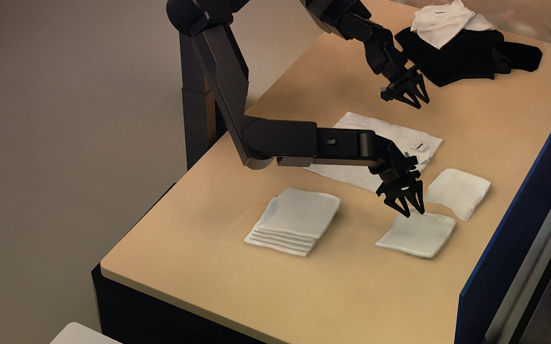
Could you tell me how far apart pixel (445, 240) and the white garment at (442, 17) really are (feet)? No need to be exact. Answer: Approximately 3 feet.
Could you tell me how far apart pixel (443, 60) and pixel (201, 49) really are (feet)? No need to be exact. Answer: Approximately 3 feet.
Could you tell me how far apart pixel (429, 194) and pixel (262, 162) really are (feet)? No need to be exact. Answer: Approximately 2 feet.
Could you tell me how far apart pixel (242, 339) and pixel (321, 259) really are (feet)? No need to be exact. Answer: Approximately 2 feet.
Give me the range from the camera to pixel (201, 49). In feet, please. No need to be exact. Answer: Roughly 8 feet.
Depth of the folded towel at (302, 208) from the viewer (feet)? No need to be exact. Answer: I'd say 9 feet.
I'd like the distance from the camera to the white garment at (442, 17). In feet, please. No need to be exact. Answer: 11 feet from the camera.
What distance separates pixel (445, 240) from the camera (feet)? No need to be exact. Answer: The depth is 9 feet.
